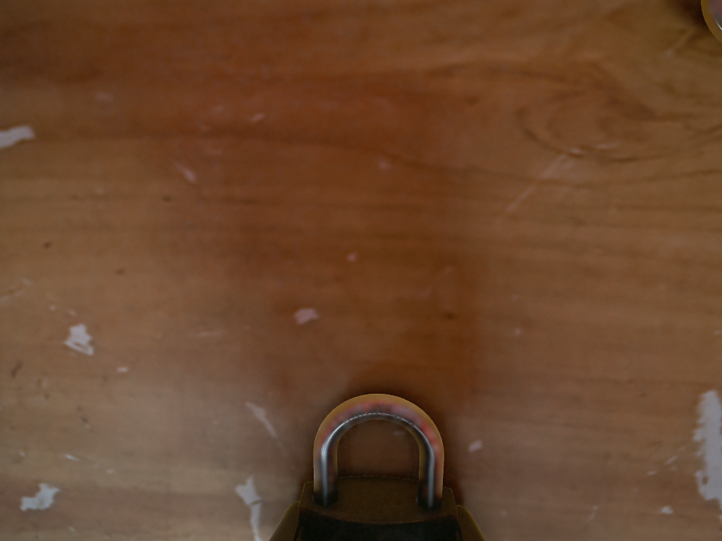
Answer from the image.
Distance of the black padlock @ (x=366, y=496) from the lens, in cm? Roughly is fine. I'd say 8 centimeters.
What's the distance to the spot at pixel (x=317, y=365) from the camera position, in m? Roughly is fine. Around 0.09 meters.
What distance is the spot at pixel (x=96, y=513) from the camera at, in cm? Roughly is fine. I'd estimate 10 centimeters.
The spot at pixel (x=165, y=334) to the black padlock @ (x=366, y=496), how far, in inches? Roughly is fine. Best guess: 2 inches.
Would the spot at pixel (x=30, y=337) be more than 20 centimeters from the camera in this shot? No
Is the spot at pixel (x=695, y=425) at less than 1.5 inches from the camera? No
